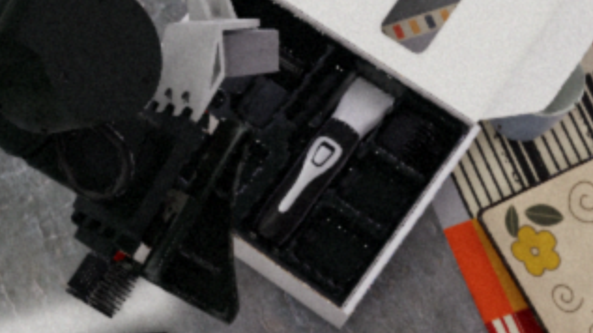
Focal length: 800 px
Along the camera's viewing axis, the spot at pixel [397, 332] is 68.9 cm out.
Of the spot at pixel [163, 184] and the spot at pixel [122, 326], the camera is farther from the spot at pixel [122, 326].
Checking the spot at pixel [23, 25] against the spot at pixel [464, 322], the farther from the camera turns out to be the spot at pixel [464, 322].
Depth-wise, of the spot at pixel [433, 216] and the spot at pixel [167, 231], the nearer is the spot at pixel [167, 231].
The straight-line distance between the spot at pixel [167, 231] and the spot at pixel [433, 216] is 37.0 cm.
